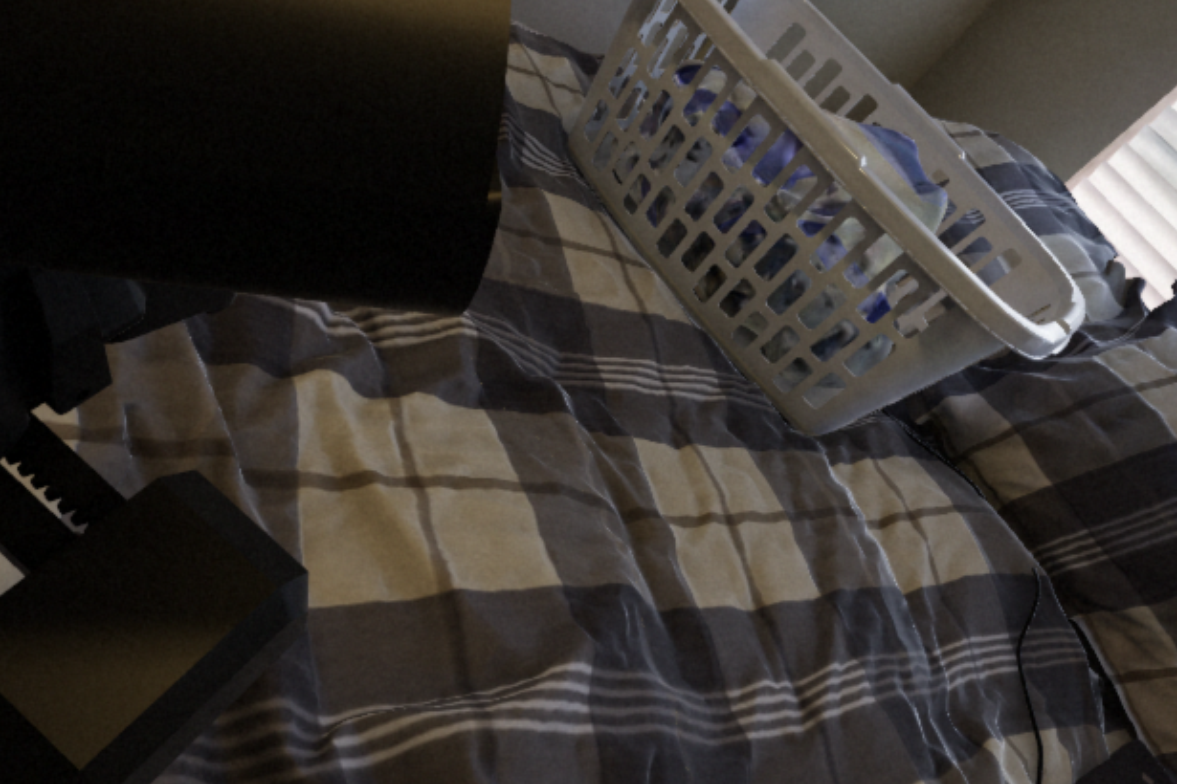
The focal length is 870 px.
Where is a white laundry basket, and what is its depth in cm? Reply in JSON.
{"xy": [894, 377], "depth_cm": 84.7}
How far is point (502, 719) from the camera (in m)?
0.428
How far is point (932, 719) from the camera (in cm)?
72.9
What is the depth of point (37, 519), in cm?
16.9
